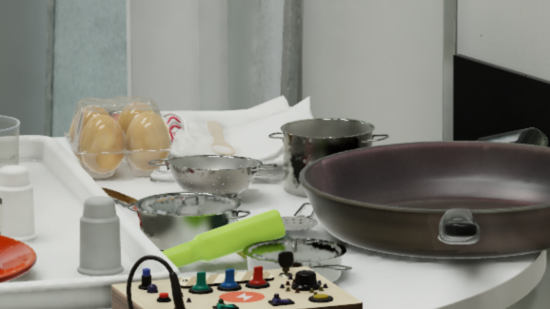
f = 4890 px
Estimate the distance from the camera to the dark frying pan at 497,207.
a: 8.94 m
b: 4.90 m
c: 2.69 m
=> b
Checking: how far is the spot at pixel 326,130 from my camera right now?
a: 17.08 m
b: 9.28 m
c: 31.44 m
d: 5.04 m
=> d
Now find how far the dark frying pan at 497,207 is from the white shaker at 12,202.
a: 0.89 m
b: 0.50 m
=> b
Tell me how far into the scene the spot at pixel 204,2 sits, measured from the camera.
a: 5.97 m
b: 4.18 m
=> a
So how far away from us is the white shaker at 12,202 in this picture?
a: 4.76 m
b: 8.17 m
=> a
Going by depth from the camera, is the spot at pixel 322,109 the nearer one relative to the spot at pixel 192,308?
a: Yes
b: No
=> b
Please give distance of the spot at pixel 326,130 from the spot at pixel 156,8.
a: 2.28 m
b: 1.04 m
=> b
